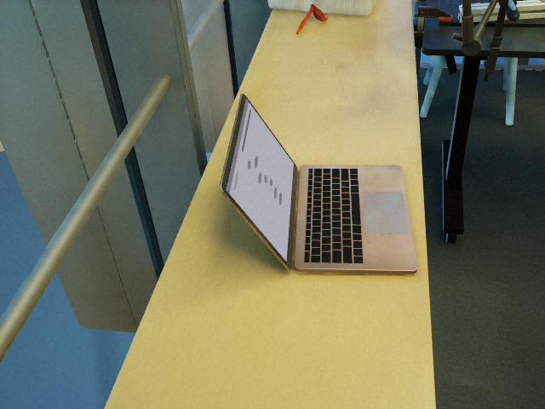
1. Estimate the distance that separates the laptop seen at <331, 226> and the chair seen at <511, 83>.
1.86 m
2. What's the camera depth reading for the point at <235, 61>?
2.32 m
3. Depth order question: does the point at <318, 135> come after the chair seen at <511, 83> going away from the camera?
nope
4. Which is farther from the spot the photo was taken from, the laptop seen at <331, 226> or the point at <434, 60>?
the point at <434, 60>
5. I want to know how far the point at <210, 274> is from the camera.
1.01 m
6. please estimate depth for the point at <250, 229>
1.10 m
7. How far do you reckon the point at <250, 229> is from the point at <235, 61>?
1.37 m
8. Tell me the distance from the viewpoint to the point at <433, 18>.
1.76 m
